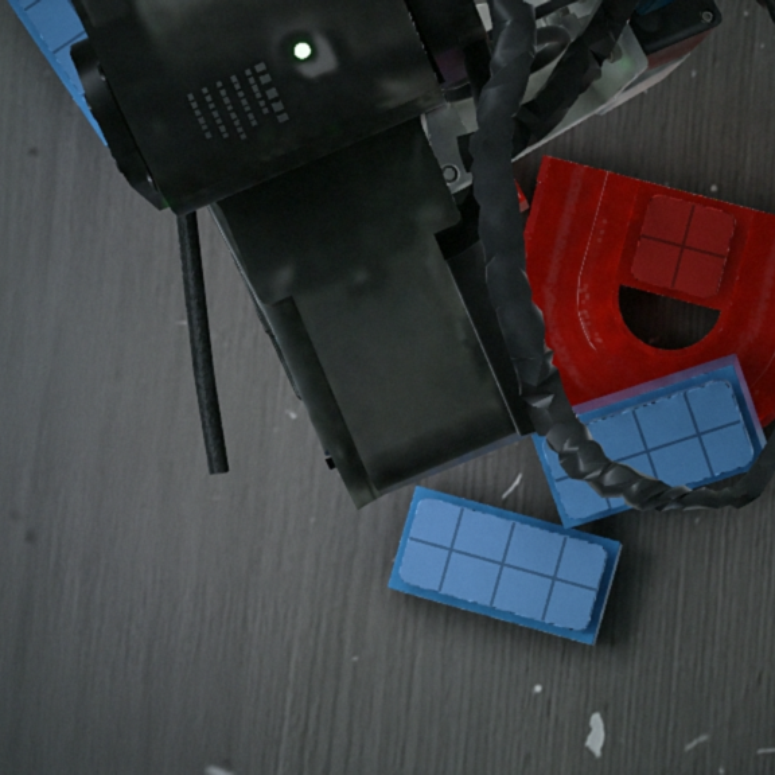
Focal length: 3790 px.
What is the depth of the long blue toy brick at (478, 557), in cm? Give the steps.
Physical size ≈ 6.4 cm
Edges: (401, 536), (609, 594)
Apparent size = √((609 - 401)² + (594 - 536)²) = 216 px
Depth = focal length × physical size / apparent size = 3790 × 6.4 / 216 = 112.3 cm
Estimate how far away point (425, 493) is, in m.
1.136
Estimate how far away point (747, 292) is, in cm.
114.5
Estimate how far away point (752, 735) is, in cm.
114.4
